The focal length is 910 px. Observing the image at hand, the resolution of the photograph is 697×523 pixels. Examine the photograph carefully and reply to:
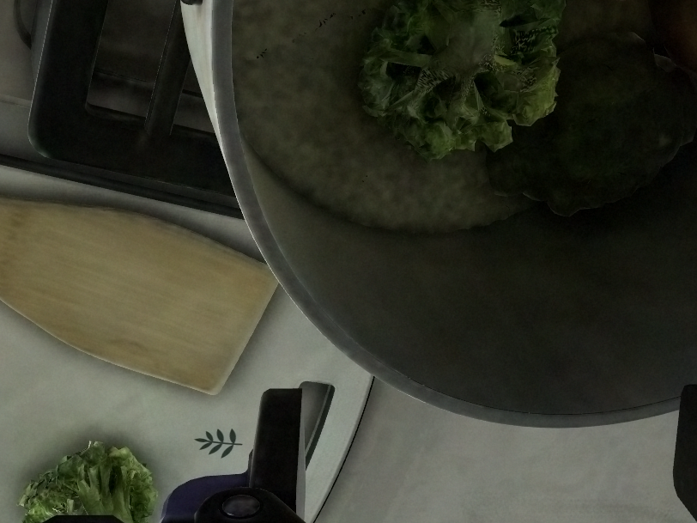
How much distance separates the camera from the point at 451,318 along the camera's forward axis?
265mm

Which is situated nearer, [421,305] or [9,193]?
[421,305]

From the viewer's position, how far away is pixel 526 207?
317mm

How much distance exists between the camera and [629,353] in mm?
258

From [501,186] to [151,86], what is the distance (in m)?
0.127

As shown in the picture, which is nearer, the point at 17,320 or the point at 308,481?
the point at 17,320

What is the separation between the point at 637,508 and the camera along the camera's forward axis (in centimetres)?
50.4

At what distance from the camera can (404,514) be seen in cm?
46.1

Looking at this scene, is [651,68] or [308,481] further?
[308,481]

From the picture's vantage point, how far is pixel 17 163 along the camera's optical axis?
32.2 centimetres

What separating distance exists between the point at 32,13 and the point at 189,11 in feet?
0.408

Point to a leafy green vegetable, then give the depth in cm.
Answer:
(497,20), 24.8 cm

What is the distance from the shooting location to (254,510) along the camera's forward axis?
11.4 cm

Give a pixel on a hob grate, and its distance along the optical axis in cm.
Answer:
[122,142], 28.6 cm

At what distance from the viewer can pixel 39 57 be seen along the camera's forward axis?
28.6cm

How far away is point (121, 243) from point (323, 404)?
0.420 feet

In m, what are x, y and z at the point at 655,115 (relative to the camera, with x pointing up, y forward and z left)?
(0.045, 0.285, -0.094)

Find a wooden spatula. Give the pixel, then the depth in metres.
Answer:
[121, 258], 0.339 metres

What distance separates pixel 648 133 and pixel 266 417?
18.5 cm

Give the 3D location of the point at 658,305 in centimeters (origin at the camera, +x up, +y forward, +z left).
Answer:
(-1.3, 27.2, -9.1)
